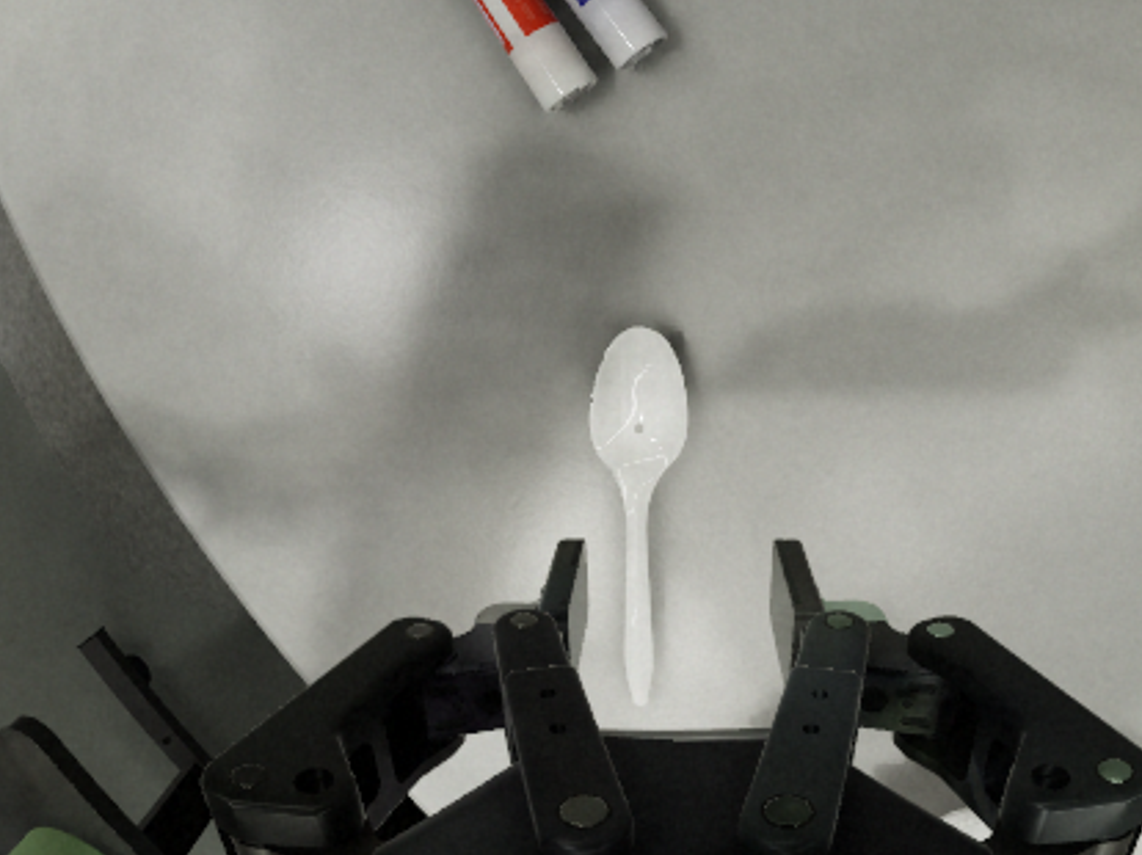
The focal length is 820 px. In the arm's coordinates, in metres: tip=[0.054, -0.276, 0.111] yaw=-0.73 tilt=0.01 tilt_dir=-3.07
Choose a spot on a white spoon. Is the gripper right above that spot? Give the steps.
White spoon: pixel (619, 401)
Spot straight below the gripper: (680, 471)
Offset right in the picture ~ -0.020 m
Offset up in the picture ~ 0.024 m
Picture right, in the arm's axes = (cos(yaw), sin(yaw)) = (cos(-0.73), sin(-0.73)) = (0.745, -0.667)
Picture up, in the arm's axes = (-sin(yaw), cos(yaw)) = (0.667, 0.745)
Move = offset right * picture right + offset up * picture up = -0.020 * (0.745, -0.667) + 0.024 * (0.667, 0.745) = (0.001, 0.031) m
Target = tip + move = (0.054, -0.276) + (0.001, 0.031) = (0.055, -0.245) m
Distance to move = sqrt(0.001**2 + 0.031**2) = 0.031 m
Lined up (within 0.02 m)? 0.031 >= 0.02, so no
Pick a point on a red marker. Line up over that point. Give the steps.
Red marker: pixel (500, 6)
Spot straight below the gripper: (680, 471)
Offset right in the picture ~ -0.052 m
Offset up in the picture ~ 0.144 m
Picture right, in the arm's axes = (cos(yaw), sin(yaw)) = (cos(-0.73), sin(-0.73)) = (0.745, -0.667)
Picture up, in the arm's axes = (-sin(yaw), cos(yaw)) = (0.667, 0.745)
Move = offset right * picture right + offset up * picture up = -0.052 * (0.745, -0.667) + 0.144 * (0.667, 0.745) = (0.057, 0.142) m
Target = tip + move = (0.054, -0.276) + (0.057, 0.142) = (0.111, -0.134) m
Distance to move = sqrt(0.057**2 + 0.142**2) = 0.153 m
Lined up before the move (within 0.02 m)? 0.153 >= 0.02, so no
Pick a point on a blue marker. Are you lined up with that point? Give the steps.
Blue marker: pixel (624, 39)
Spot straight below the gripper: (680, 471)
Offset right in the picture ~ -0.015 m
Offset up in the picture ~ 0.133 m
Picture right, in the arm's axes = (cos(yaw), sin(yaw)) = (cos(-0.73), sin(-0.73)) = (0.745, -0.667)
Picture up, in the arm's axes = (-sin(yaw), cos(yaw)) = (0.667, 0.745)
Move = offset right * picture right + offset up * picture up = -0.015 * (0.745, -0.667) + 0.133 * (0.667, 0.745) = (0.078, 0.109) m
Target = tip + move = (0.054, -0.276) + (0.078, 0.109) = (0.132, -0.167) m
Distance to move = sqrt(0.078**2 + 0.109**2) = 0.134 m
Lined up (within 0.02 m)? 0.134 >= 0.02, so no
